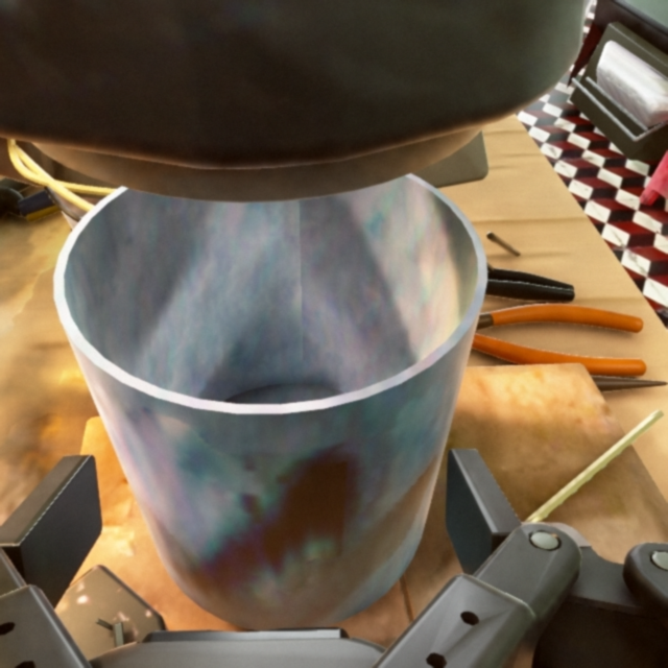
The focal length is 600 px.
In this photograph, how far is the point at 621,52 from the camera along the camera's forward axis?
159.2 cm

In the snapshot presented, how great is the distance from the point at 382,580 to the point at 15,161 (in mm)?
189

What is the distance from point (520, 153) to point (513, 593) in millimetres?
406

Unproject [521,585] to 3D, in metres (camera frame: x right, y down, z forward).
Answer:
(0.029, 0.038, 0.091)

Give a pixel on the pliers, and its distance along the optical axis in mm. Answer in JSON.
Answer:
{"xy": [576, 311], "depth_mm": 304}

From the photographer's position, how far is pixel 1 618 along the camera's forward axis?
7.9cm

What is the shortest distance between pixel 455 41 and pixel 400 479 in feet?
0.32

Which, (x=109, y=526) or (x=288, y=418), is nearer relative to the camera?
(x=288, y=418)

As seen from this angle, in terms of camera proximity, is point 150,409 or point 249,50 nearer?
point 249,50

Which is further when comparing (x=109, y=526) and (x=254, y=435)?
(x=109, y=526)

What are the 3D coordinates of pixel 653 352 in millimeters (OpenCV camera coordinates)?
(160, 9, 299)

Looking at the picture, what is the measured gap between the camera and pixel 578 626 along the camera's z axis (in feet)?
0.33

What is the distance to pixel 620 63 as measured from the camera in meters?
1.54

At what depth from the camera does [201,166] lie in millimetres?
62

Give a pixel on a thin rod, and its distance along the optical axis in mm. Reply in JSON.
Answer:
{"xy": [552, 503], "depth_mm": 205}

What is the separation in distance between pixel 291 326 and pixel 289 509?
10.1 cm

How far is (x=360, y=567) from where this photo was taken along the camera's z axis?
0.16 metres

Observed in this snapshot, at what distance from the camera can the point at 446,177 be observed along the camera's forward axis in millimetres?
222

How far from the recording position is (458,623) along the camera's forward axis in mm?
78
